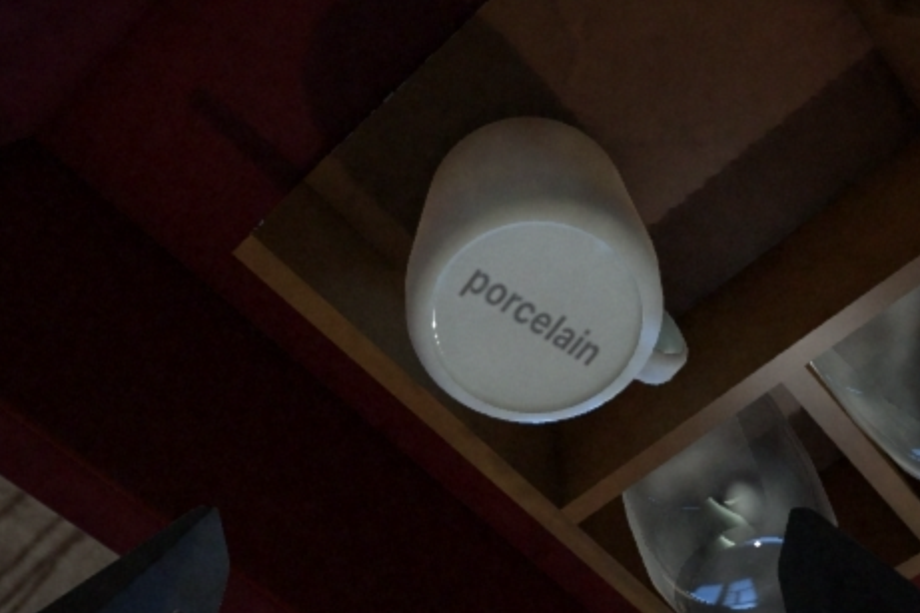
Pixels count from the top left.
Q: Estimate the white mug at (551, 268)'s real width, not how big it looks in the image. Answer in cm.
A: 6.8 cm
